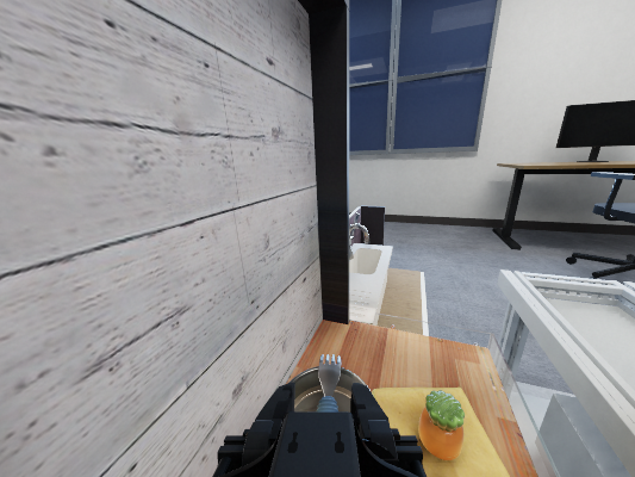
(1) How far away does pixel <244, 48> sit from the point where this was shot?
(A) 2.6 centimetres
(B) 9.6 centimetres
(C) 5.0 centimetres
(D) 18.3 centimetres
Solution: D
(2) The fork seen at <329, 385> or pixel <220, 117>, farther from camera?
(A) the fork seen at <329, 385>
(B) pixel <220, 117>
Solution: A
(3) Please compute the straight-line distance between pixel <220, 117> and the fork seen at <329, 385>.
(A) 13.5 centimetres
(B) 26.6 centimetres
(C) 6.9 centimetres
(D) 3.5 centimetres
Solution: B
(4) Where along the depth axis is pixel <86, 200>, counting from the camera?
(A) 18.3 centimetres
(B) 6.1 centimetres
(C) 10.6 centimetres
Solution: C
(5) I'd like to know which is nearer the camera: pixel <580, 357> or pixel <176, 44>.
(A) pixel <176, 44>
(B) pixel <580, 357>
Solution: A
